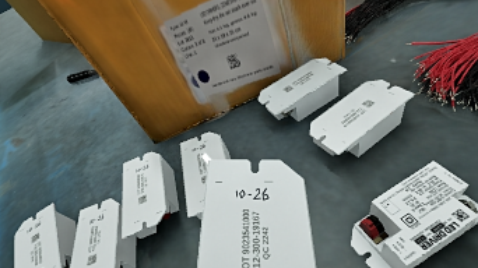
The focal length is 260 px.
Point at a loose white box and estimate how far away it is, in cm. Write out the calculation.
Position in the image: (319, 84)
Endpoints: (269, 112), (343, 67)
Apparent size = sqrt((343 - 269)^2 + (112 - 67)^2) = 87 px
Physical size: about 8.4 cm
Distance = focal length * physical size / apparent size = 260 * 8.4 / 87 = 25.1 cm
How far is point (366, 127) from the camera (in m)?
0.202
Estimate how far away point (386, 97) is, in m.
0.214
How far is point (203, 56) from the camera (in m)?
0.246
